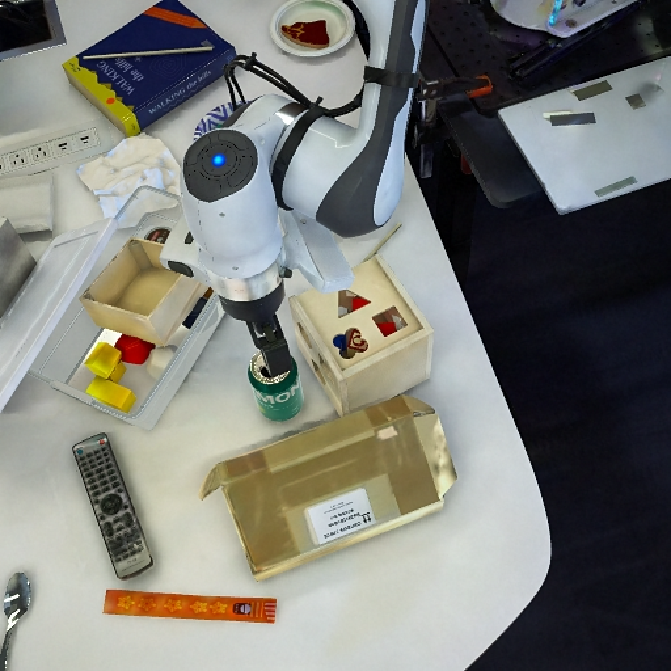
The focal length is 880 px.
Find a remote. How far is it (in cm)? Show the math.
Position in the image: (118, 544)
Edges: (94, 513), (130, 500)
Size in the image = √((130 - 94)² + (513 - 500)²) = 38 px
True size ≈ 5.0 cm
Depth = focal length · true size / size in the image = 880 · 5.0 / 38 = 115.8 cm
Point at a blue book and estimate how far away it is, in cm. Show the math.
Position in the image: (173, 76)
Edges: (91, 104), (208, 25)
Size in the image = √((208 - 91)² + (104 - 25)²) = 141 px
True size ≈ 24.6 cm
Depth = focal length · true size / size in the image = 880 · 24.6 / 141 = 153.5 cm
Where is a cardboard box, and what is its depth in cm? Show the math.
Position in the image: (309, 494)
Edges: (233, 524), (446, 442)
Size in the image = √((446 - 233)² + (524 - 442)²) = 228 px
True size ≈ 28.5 cm
Depth = focal length · true size / size in the image = 880 · 28.5 / 228 = 110.0 cm
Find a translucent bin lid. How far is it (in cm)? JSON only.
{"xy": [79, 253], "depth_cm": 124.7}
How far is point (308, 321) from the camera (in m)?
1.136
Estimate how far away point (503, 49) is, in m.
1.316
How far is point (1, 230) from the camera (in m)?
1.252
